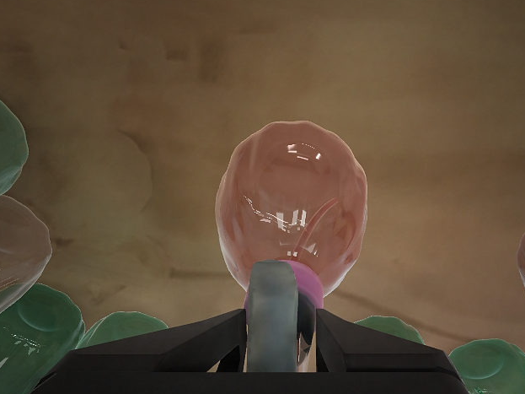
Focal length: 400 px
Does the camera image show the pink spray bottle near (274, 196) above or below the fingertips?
above
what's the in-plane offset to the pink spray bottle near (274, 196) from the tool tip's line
left by 0.5 centimeters and up by 3.9 centimeters
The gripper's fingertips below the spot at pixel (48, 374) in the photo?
no
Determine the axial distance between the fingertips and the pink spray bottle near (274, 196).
4.3 centimeters
